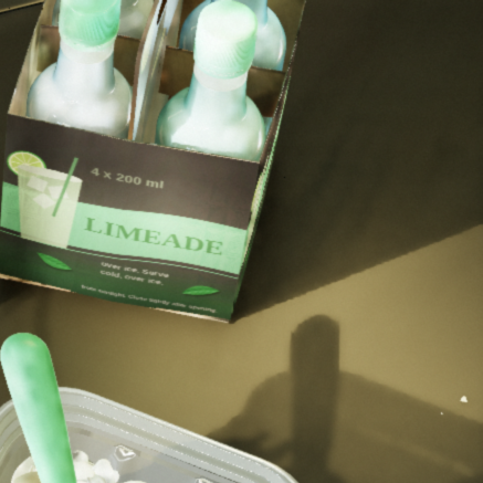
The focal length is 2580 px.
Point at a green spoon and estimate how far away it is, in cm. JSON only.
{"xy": [40, 403], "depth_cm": 106.2}
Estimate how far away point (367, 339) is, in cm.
118.3
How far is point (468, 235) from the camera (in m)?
1.224
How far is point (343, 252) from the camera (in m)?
1.214
